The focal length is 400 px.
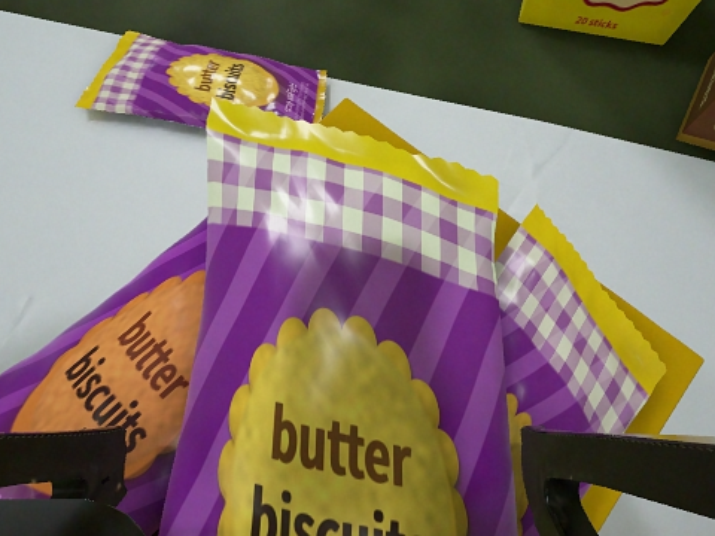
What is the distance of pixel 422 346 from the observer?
0.102m

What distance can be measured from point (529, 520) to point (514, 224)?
9.8 cm

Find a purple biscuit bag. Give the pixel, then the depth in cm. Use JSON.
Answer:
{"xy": [315, 353], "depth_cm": 10.0}

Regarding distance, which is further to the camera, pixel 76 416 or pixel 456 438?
pixel 76 416

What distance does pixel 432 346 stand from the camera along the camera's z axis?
0.338 ft

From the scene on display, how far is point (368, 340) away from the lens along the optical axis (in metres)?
0.101

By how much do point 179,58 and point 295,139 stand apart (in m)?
0.246

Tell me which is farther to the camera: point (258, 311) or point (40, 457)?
point (258, 311)

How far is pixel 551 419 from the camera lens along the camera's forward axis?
0.366 feet

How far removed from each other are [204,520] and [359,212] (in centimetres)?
8.5

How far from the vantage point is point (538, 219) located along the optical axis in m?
0.143

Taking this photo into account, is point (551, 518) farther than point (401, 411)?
No

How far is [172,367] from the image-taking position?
0.389 ft

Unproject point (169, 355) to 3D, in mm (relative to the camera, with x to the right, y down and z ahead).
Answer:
(-55, 25, 120)

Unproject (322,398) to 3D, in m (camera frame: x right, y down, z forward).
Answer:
(-0.008, 0.031, 0.096)

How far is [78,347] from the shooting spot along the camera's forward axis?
0.409 feet

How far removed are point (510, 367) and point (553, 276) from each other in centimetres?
3.5

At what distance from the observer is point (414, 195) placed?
121 millimetres
